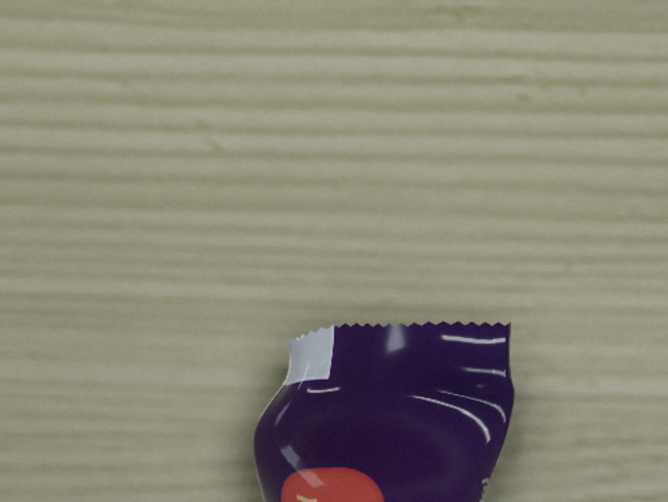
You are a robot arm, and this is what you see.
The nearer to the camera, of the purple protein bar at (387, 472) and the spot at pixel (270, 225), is the purple protein bar at (387, 472).
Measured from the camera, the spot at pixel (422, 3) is 223 mm away.
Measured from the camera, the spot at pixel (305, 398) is 175 mm away.
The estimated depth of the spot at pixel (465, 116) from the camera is 213 mm.
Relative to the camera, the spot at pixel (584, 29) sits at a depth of 220 mm.
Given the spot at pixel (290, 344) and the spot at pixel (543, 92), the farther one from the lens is the spot at pixel (543, 92).
